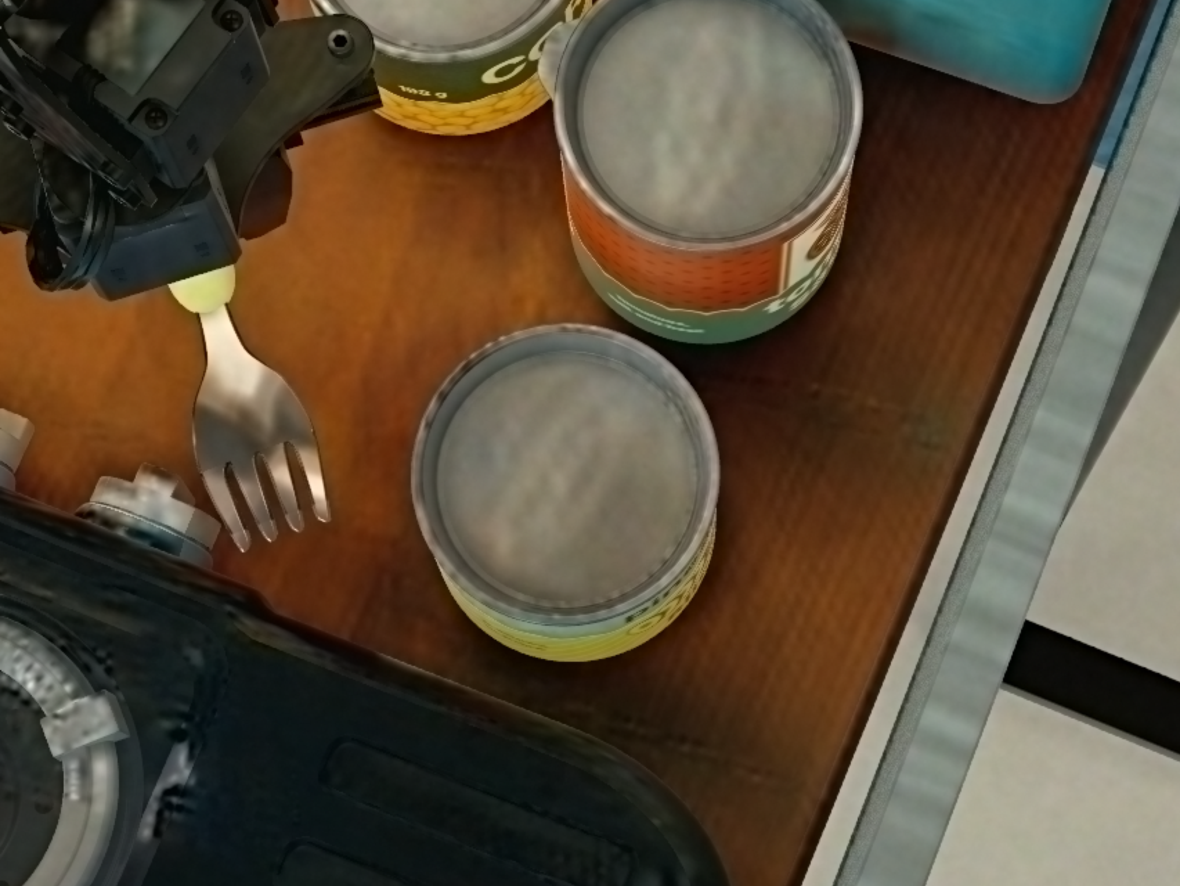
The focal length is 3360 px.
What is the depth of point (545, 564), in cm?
72.4
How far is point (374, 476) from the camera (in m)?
0.777
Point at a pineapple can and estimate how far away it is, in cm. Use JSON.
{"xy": [578, 434], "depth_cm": 73.2}
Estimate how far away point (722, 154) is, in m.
0.722
